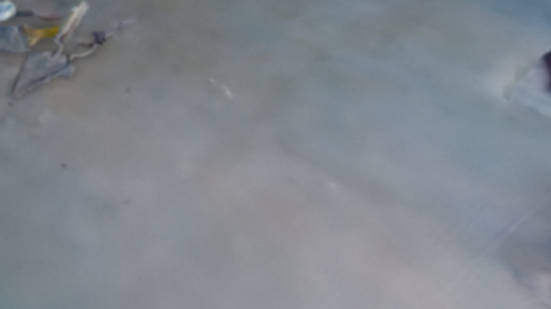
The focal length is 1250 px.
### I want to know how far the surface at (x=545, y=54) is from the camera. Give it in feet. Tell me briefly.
Looks like 11.6 ft.

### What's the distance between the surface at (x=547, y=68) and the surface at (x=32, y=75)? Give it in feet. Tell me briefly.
4.6 ft

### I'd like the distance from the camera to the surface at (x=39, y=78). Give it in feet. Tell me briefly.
Around 10.8 ft.

